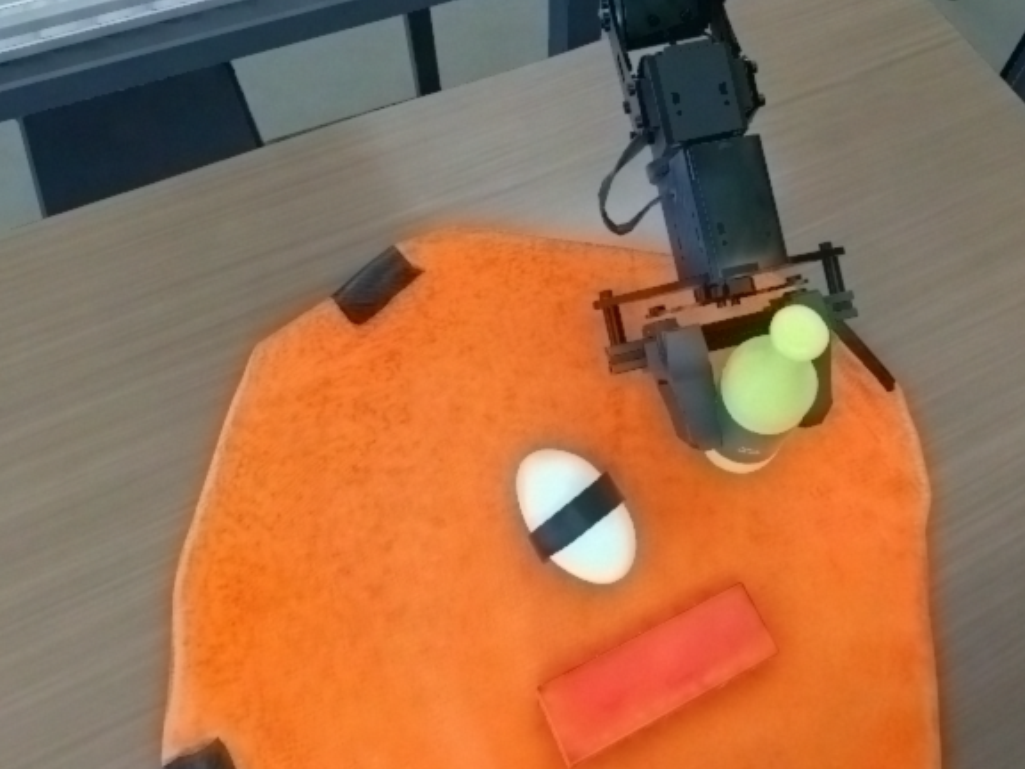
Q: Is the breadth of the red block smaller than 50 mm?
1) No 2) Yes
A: 2
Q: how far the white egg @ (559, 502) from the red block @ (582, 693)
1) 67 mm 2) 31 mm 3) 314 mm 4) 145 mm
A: 1
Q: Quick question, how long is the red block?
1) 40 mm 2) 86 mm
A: 2
